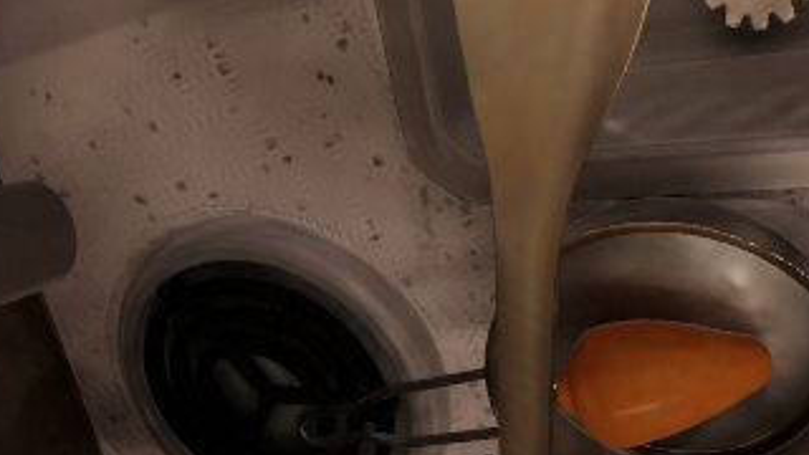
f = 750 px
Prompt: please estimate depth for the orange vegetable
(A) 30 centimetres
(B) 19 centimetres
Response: (B) 19 centimetres

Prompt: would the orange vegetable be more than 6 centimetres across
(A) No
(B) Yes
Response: (A) No

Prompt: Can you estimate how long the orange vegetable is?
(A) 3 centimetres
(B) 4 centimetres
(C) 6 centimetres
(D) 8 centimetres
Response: (C) 6 centimetres

